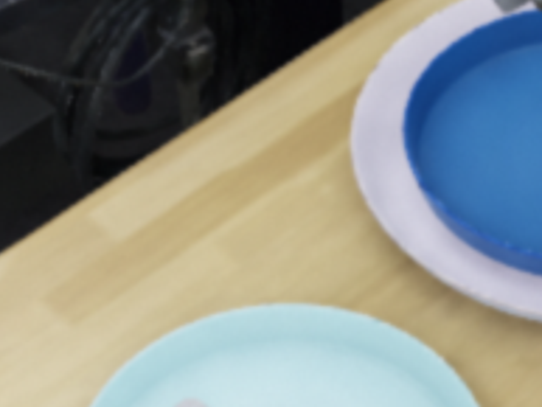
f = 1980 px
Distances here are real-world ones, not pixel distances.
The estimated distance from pixel (450, 270) to pixel (476, 220) is 3cm.
The image puts pixel (476, 220) at a depth of 97cm.
Pixel (523, 256) sits 93cm from the camera.
The image puts pixel (450, 270) at a depth of 96cm.
Pixel (313, 332) is at a depth of 93cm.
